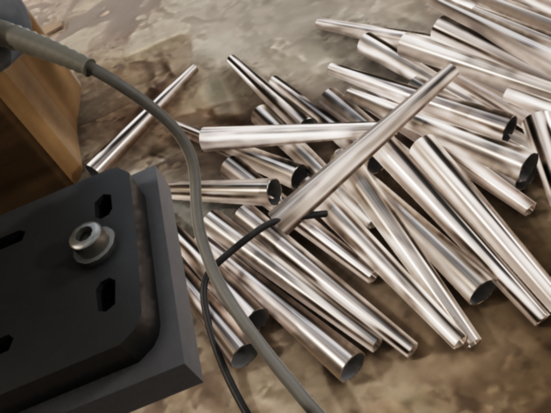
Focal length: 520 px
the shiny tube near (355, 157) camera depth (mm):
349
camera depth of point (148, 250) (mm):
155
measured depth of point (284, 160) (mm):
402
